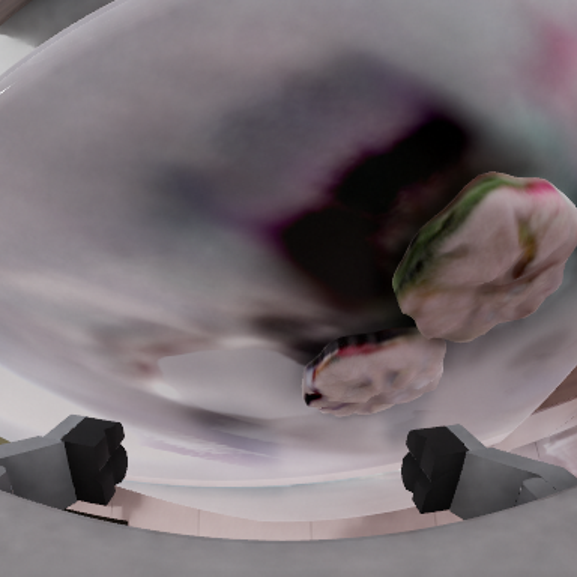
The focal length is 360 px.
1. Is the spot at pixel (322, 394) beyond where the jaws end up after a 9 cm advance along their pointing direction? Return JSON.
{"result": false}
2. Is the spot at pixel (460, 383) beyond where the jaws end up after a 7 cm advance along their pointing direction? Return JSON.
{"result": true}
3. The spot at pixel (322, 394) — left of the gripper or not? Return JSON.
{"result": false}
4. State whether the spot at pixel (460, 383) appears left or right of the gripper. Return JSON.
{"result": "right"}
